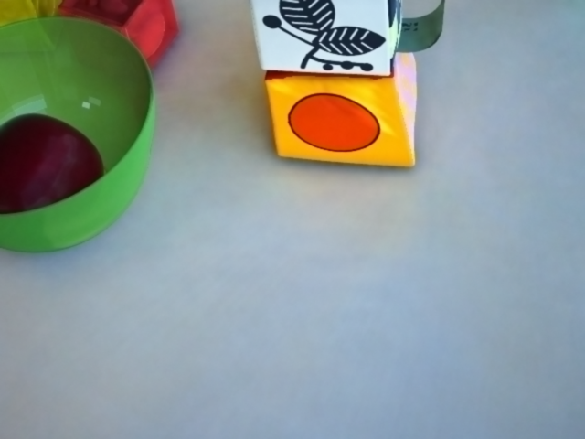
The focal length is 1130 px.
depth difference (the surface at (106, 0) farther than the surface at (332, 329)) - 4.0 inches
distance the surface at (191, 336) to the surface at (228, 213) - 3.5 inches
measured distance the surface at (106, 0) to the surface at (90, 159) - 5.4 inches
the surface at (228, 213) depth estimate - 27.8 inches
